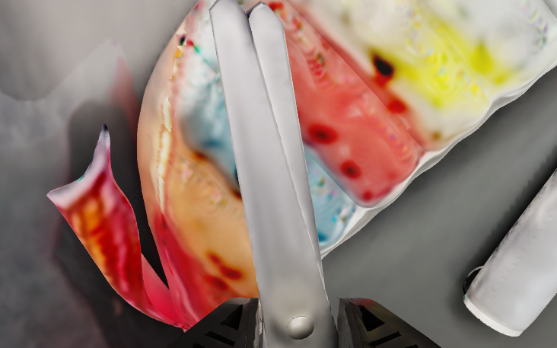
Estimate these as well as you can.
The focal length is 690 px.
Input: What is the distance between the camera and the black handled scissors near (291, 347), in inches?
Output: It's about 4.0 in away.
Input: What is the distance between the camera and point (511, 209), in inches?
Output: It's about 7.2 in away.
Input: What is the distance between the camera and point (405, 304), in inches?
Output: It's about 7.5 in away.
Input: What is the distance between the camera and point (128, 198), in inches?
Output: It's about 6.6 in away.
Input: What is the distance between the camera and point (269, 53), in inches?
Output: It's about 3.3 in away.
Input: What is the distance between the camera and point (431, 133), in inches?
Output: It's about 5.8 in away.
